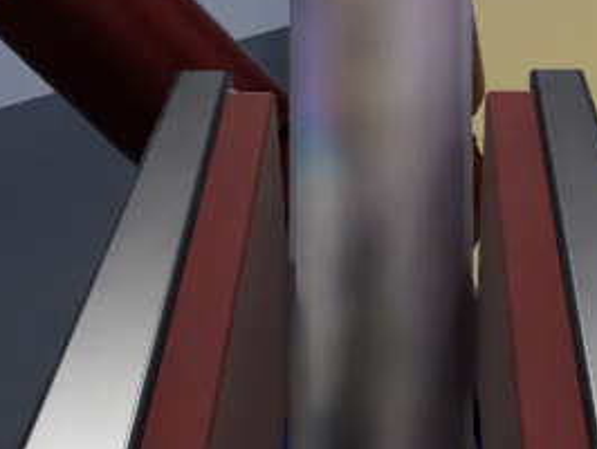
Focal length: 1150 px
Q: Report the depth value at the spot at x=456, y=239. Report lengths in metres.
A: 0.083 metres
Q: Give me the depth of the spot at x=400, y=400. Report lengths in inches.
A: 3.3 inches
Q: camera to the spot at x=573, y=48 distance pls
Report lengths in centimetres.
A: 114.3 centimetres
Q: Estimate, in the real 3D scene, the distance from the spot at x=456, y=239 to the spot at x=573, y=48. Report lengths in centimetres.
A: 110.8 centimetres
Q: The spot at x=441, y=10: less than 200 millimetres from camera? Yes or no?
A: yes
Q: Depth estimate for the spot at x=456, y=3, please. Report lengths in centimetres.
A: 8.2 centimetres
